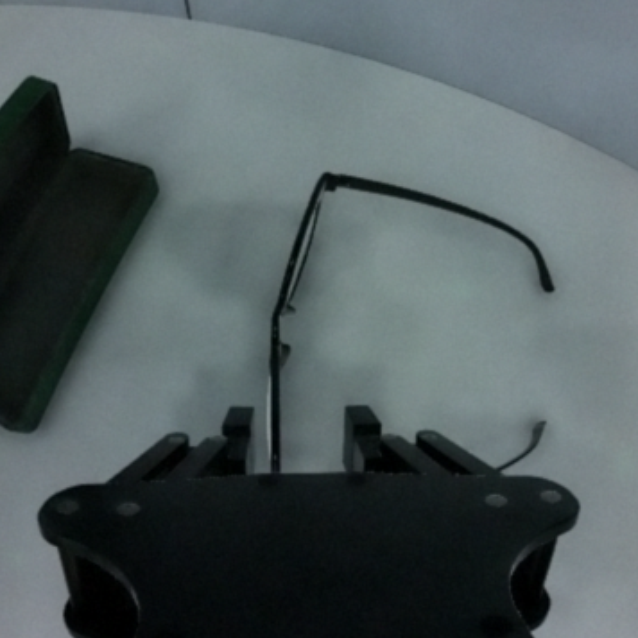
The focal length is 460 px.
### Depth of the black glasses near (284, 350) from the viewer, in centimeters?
approximately 18.6 centimeters

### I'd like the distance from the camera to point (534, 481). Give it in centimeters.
approximately 7.5 centimeters

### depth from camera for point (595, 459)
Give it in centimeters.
approximately 21.7 centimeters

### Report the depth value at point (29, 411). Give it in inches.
approximately 7.3 inches

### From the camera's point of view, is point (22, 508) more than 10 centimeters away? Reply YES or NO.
YES

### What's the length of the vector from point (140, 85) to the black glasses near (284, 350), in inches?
approximately 9.0 inches

